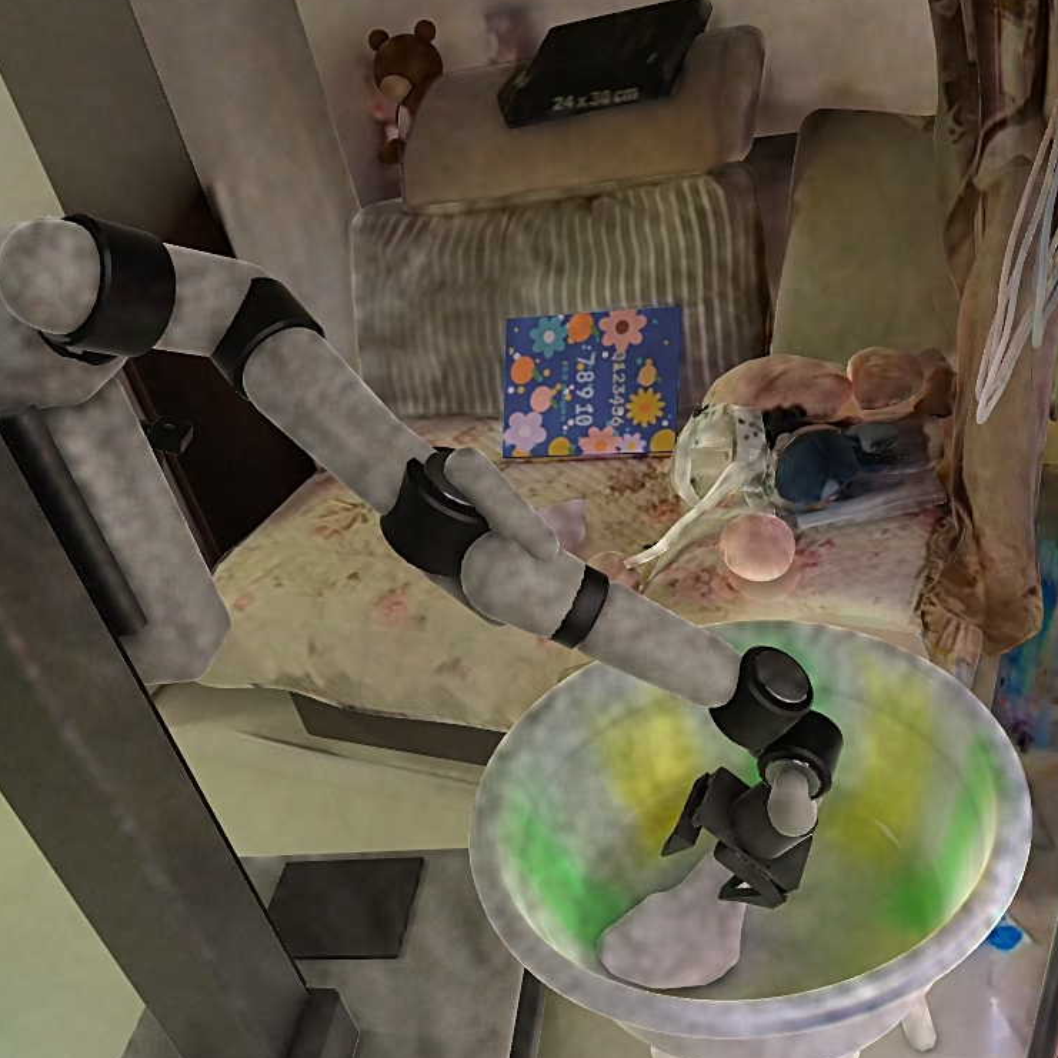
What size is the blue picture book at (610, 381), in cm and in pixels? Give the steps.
Actual size ≈ 29.3 cm
Edge pixels: (504, 386), (679, 379)
Size in pixels = √((679 − 504)² + (386 − 379)²) = 175 px
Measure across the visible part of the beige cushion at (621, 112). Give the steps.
Actual size ≈ 63.1 cm
Edge pixels: (398, 147), (759, 92)
Size in pixels = √((759 − 398)² + (147 − 92)²) = 365 px
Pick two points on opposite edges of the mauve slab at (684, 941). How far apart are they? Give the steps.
Actual size ≈ 10.7 cm
Edge pixels: (651, 895), (713, 980)
Size in pixels = √((713 − 651)² + (980 − 895)²) = 105 px
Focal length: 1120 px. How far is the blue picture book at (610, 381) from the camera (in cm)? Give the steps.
Distance from the camera = focal length × actual size / size in pixels = 1120 × 29.3 / 175 = 187.5 cm
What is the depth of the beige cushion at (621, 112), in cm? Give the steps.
Distance from the camera = focal length × actual size / size in pixels = 1120 × 63.1 / 365 = 193.6 cm
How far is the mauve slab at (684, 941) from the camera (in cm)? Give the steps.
Distance from the camera = focal length × actual size / size in pixels = 1120 × 10.7 / 105 = 114.1 cm
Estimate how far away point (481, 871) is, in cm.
98.3
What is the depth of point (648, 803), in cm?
120.9
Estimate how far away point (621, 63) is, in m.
1.785
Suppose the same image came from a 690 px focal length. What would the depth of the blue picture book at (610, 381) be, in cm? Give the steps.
Distance from the camera = focal length × actual size / size in pixels = 690 × 29.3 / 175 = 115.5 cm
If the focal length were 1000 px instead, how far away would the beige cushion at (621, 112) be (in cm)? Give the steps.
Distance from the camera = focal length × actual size / size in pixels = 1000 × 63.1 / 365 = 172.9 cm
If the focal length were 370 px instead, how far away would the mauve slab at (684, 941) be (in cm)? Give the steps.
Distance from the camera = focal length × actual size / size in pixels = 370 × 10.7 / 105 = 37.7 cm
